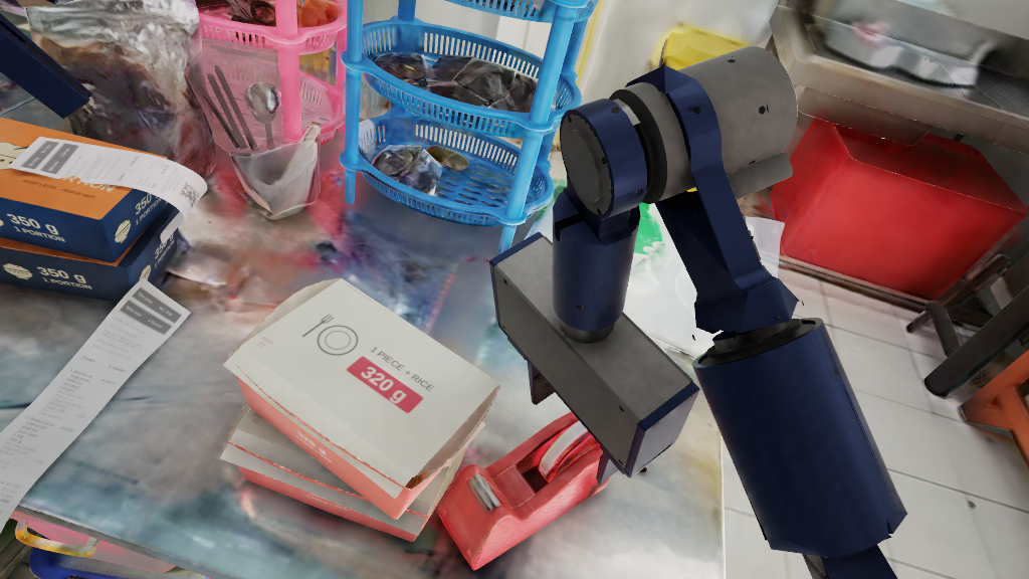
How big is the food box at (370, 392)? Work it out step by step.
Actual span ≈ 19.2 cm
Edge pixels: (270, 313), (455, 459)
Apparent span = √((455 - 270)² + (459 - 313)²) = 236 px
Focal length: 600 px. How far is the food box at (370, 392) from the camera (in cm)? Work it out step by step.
Distance from the camera = focal length × actual span / apparent span = 600 × 19.2 / 236 = 48.8 cm
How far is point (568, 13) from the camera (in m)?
0.591
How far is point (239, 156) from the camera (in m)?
0.729
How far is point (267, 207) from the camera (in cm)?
75.0
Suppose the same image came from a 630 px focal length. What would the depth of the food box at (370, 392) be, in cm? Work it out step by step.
Distance from the camera = focal length × actual span / apparent span = 630 × 19.2 / 236 = 51.3 cm
